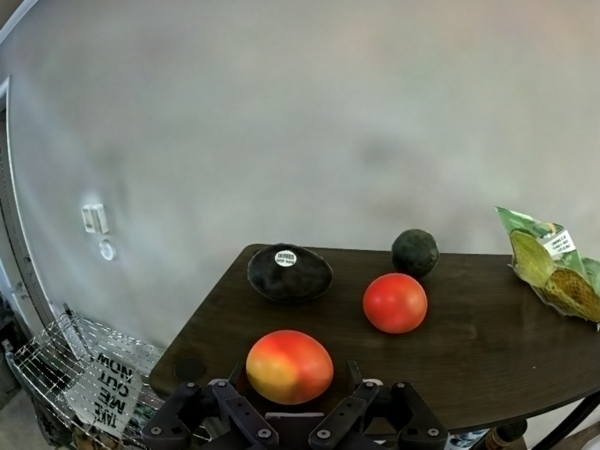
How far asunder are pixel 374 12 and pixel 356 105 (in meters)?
0.194

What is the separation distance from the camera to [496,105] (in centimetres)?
38.7

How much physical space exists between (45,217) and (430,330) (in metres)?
1.238

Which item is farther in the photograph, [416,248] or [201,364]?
[416,248]

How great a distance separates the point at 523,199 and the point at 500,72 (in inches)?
10.64

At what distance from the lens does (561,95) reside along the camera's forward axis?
333 mm

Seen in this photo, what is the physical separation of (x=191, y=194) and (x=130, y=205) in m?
0.213

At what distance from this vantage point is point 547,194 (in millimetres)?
413

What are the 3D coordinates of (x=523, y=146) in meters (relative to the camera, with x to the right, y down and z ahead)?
(0.458, -0.161, 0.398)

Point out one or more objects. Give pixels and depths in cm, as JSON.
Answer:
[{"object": "dark avocado", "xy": [299, 279], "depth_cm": 26.4}]

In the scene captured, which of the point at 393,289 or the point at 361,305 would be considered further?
the point at 361,305

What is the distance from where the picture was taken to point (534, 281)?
0.256 m

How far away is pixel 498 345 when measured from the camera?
19.7 cm

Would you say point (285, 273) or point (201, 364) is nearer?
point (201, 364)

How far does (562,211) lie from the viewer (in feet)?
1.356

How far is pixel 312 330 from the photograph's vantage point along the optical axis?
0.814 ft

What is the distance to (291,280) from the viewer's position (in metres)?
0.263

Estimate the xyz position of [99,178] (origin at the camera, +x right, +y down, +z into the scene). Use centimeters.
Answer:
(-56.7, -13.2, 60.1)
